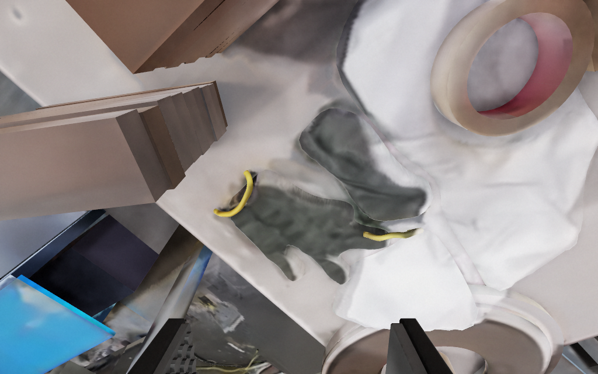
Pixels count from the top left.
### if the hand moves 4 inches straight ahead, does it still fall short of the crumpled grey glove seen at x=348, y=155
Yes.

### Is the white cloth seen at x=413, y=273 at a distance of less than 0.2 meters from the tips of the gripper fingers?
No.

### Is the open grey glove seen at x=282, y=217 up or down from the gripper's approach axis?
In the end effector's frame, the vertical direction toward the open grey glove seen at x=282, y=217 is down.

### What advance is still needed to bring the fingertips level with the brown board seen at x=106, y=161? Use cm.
Roughly 6 centimeters.

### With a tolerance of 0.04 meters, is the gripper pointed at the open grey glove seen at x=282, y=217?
No.

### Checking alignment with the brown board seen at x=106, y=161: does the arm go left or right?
Left, I think.

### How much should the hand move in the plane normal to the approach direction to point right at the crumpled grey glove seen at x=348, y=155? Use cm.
Move 5 centimeters to the right and 3 centimeters up.

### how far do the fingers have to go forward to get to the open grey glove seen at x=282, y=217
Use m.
0.23 meters ahead.

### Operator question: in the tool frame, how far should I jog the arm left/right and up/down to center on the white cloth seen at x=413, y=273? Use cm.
The sideways and vertical offset from the gripper's axis to the white cloth seen at x=413, y=273 is 16 centimeters to the right and 14 centimeters down.

